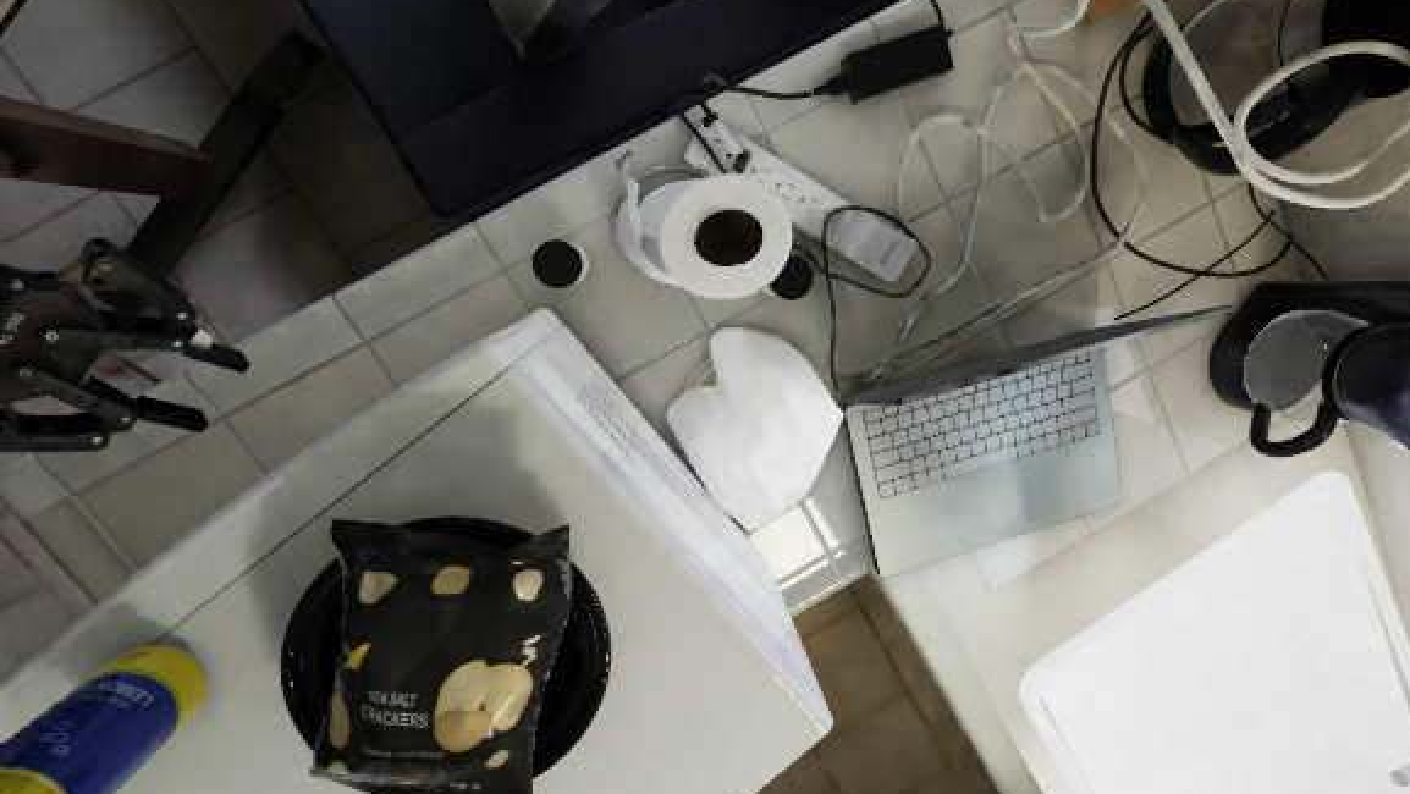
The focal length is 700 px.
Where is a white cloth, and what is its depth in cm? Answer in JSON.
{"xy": [778, 423], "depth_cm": 73.4}
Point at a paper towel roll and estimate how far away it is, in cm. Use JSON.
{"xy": [663, 221], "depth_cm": 46.0}
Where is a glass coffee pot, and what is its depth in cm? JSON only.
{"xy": [1303, 382], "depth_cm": 77.3}
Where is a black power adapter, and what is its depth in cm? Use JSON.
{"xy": [866, 84], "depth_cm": 72.0}
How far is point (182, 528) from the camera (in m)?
0.70
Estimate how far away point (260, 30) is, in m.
1.42
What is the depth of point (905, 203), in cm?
78.2
